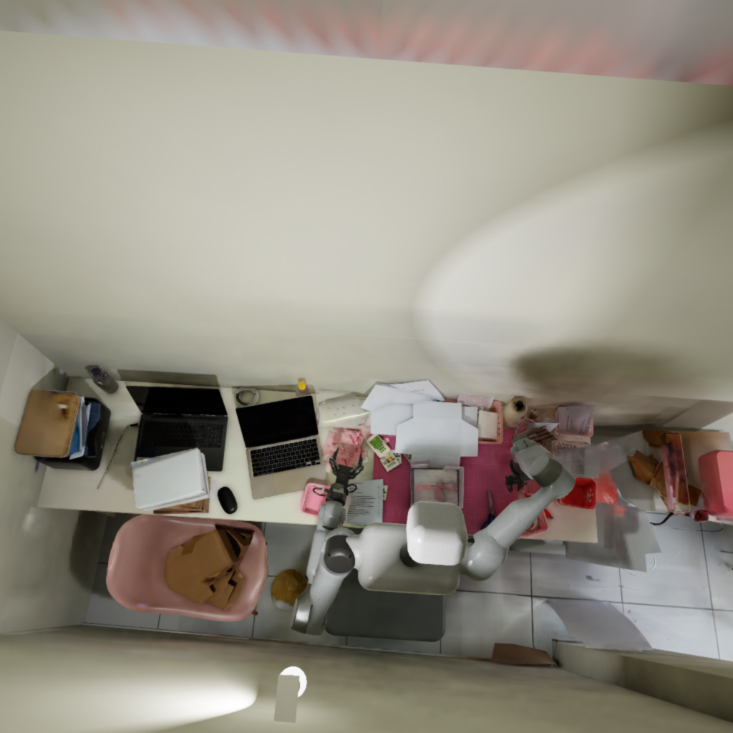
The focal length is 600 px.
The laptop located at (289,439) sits 2.55 m from the camera.
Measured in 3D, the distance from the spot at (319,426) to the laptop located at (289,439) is 0.14 m.
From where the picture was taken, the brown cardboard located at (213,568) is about 2.61 m away.
